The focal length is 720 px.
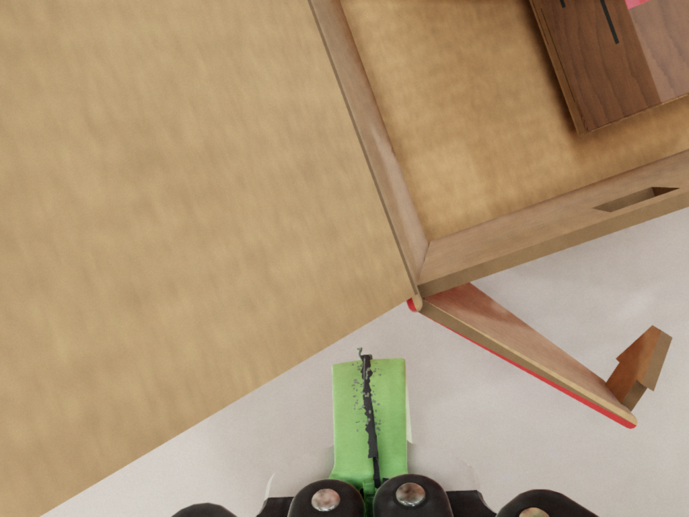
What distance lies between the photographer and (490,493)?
0.760 ft

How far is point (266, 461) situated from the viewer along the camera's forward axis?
0.794 feet

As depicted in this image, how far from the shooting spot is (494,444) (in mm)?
230

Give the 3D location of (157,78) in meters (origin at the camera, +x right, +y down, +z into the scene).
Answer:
(-0.024, -0.023, 0.092)

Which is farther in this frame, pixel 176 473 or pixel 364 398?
pixel 176 473

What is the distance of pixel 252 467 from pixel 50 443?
18.2 cm

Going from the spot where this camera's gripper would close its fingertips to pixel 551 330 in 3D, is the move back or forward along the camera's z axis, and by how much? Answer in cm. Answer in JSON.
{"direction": "forward", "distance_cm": 6.5}

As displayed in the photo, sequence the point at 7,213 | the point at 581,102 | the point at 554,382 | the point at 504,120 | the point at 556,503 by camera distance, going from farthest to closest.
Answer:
1. the point at 504,120
2. the point at 581,102
3. the point at 554,382
4. the point at 556,503
5. the point at 7,213

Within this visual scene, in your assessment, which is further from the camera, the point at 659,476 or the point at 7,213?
the point at 659,476

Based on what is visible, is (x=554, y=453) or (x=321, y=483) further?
(x=554, y=453)

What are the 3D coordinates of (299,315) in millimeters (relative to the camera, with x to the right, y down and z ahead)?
(-6, 8, 102)

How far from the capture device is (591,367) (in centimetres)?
22.3

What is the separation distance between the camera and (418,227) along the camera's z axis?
201mm

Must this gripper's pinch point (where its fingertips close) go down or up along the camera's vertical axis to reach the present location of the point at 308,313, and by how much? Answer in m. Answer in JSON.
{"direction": "up", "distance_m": 0.022}

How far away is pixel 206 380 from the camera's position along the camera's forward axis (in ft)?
0.28

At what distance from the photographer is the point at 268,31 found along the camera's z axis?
113mm

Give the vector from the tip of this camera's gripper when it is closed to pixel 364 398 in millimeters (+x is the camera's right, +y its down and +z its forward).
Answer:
(-2, -3, -18)

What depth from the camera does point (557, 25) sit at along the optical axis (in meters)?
0.18

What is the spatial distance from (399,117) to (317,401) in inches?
3.75

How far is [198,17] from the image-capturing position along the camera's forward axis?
0.10m

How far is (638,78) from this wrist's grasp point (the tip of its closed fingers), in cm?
9.5

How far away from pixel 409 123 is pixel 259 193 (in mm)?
128

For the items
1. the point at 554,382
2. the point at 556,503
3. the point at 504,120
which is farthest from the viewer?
the point at 504,120

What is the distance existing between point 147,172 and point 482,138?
0.489 feet

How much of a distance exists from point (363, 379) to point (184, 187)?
0.07 m

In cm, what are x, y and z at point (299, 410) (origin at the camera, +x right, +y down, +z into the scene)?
(-1.5, 5.0, 23.9)
